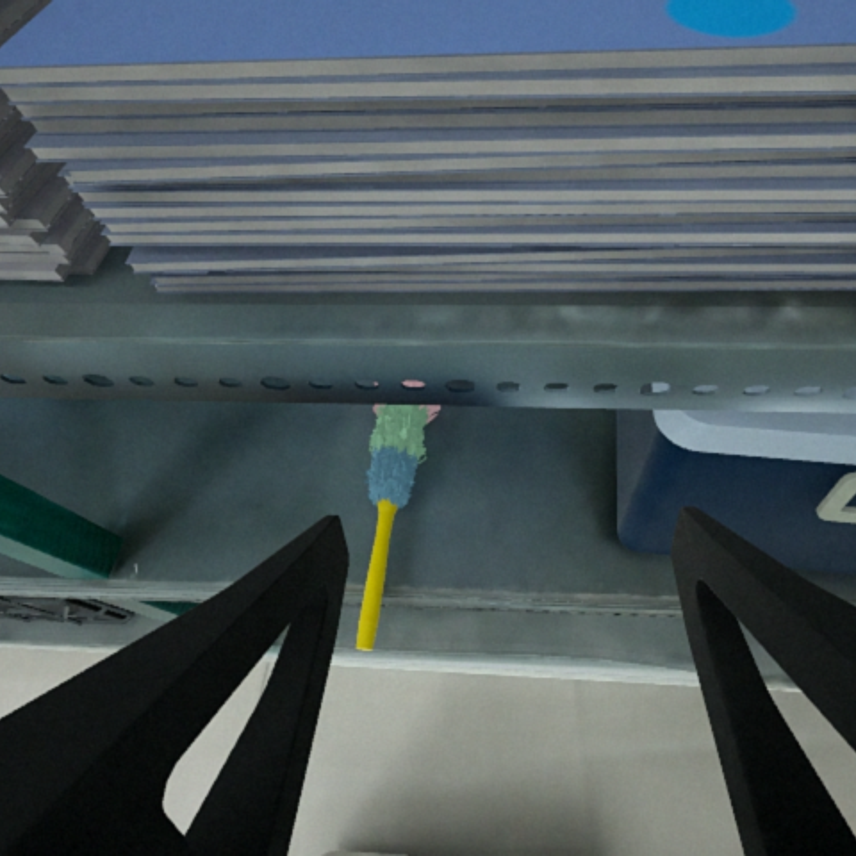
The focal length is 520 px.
[request] What lateral offset do the fingertips have to make up to be aligned with the spot at (557,109), in centimeters? Answer in JSON. Use signs: + is right.
[reply] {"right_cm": 1.3}
[request] What's the lateral misalignment of the spot at (181,0) relative to the jaws, in centimeters? Answer in JSON. Count right as positive.
[reply] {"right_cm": -9.8}
[request] What is the separation between the fingertips and the spot at (698,72), in centimeters? Answer in JSON.
[reply] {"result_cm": 12.2}
[request] How far ahead of your fingertips is the spot at (557,109), counting only the way the gripper faces, in centimeters? Answer in JSON.
[reply] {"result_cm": 8.3}
[request] how much further does the gripper need to advance to be level with the spot at (181,0)
Use centimeters. Answer in JSON.
[reply] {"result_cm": 11.2}
